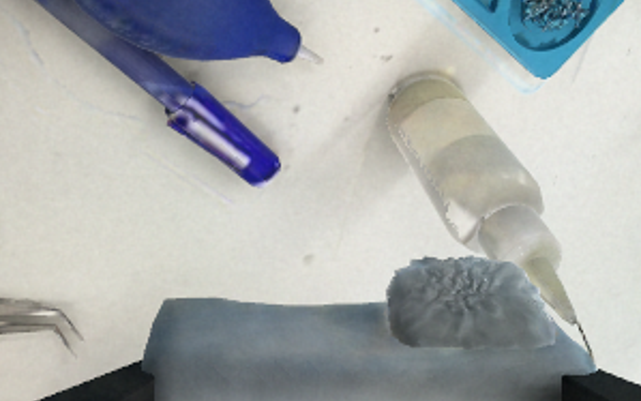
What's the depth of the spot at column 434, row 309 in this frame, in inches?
About 2.4 inches
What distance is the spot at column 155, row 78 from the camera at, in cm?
About 20.7 centimeters
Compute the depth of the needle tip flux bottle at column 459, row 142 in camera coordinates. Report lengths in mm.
About 210 millimeters
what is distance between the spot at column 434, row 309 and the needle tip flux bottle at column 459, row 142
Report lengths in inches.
About 6.1 inches
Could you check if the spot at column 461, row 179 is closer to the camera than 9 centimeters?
No
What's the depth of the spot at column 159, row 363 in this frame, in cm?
About 5.8 centimeters
